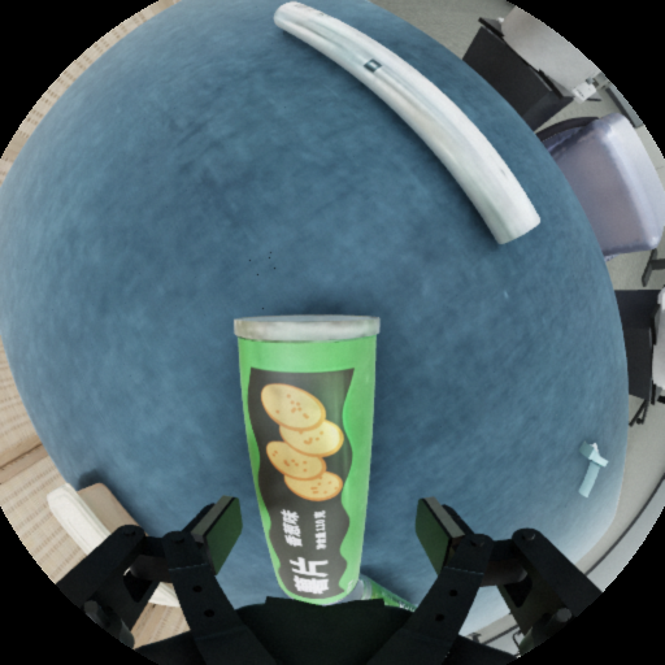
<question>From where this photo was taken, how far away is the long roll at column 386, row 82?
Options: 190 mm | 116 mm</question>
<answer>116 mm</answer>
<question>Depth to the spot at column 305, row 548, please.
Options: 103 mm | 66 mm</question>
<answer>103 mm</answer>
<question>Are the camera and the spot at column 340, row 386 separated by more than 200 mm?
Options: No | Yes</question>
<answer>No</answer>
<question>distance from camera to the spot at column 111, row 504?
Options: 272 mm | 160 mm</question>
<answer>160 mm</answer>
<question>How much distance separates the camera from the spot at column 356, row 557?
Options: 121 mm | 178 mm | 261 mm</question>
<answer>121 mm</answer>
